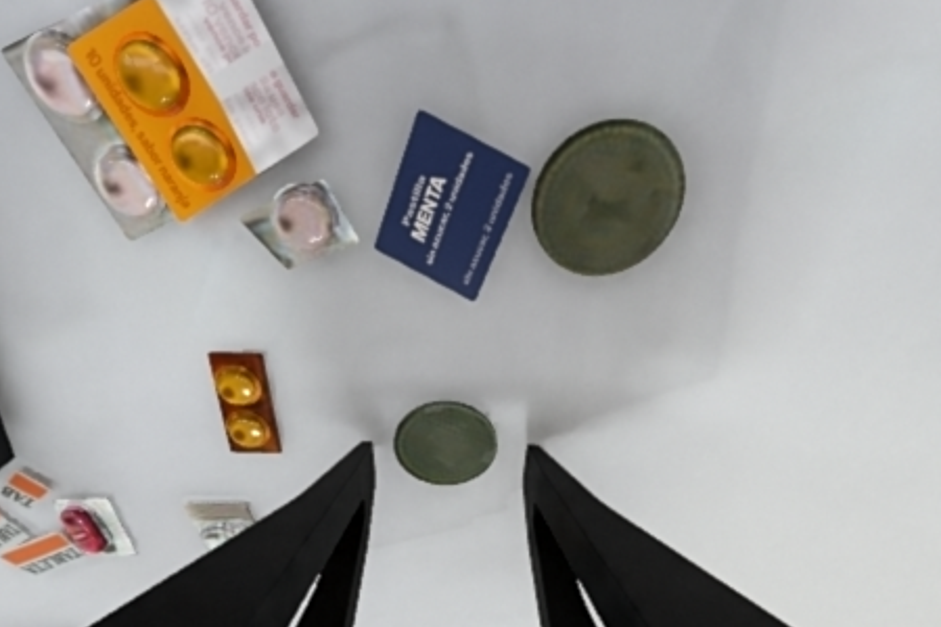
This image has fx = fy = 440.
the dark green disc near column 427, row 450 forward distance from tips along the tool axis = 6 mm
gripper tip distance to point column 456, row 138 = 76 mm
